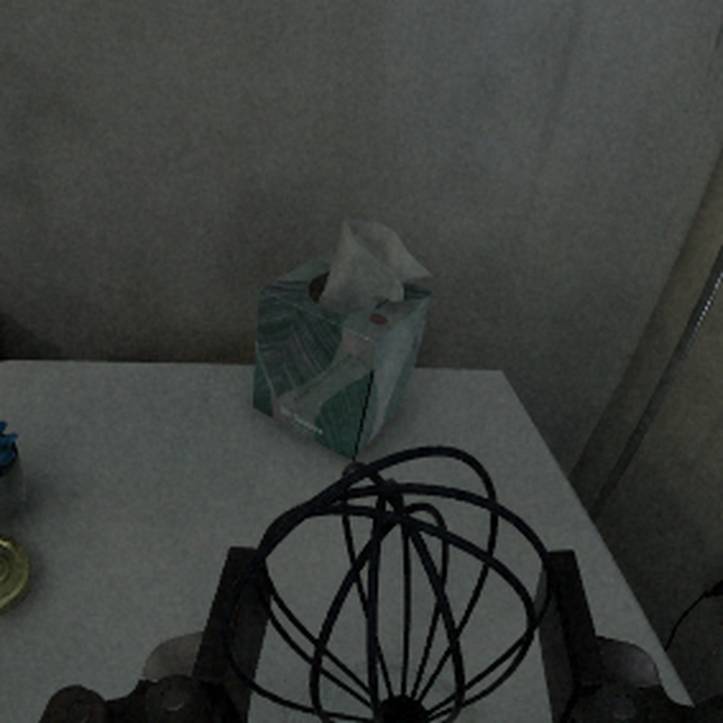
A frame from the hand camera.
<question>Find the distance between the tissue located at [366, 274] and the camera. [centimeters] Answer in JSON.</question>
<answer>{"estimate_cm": 46.3}</answer>
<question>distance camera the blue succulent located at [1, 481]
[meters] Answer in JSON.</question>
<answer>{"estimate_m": 0.353}</answer>
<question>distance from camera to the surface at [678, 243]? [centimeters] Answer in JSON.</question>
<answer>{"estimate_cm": 84.1}</answer>
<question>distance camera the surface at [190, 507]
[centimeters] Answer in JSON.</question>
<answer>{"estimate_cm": 43.3}</answer>
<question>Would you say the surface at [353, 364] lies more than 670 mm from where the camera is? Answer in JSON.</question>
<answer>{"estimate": false}</answer>
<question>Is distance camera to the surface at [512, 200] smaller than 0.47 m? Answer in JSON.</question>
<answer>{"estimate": false}</answer>
